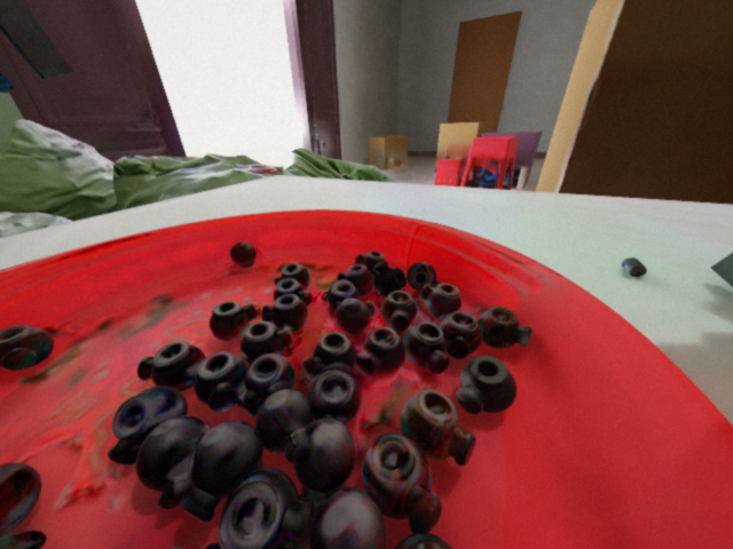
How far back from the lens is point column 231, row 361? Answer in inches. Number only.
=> 3.3
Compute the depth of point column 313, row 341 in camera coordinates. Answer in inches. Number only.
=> 4.5
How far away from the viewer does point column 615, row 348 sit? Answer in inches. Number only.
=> 3.1
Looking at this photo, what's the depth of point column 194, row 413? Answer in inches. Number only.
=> 3.3
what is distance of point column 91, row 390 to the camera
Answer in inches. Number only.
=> 3.6
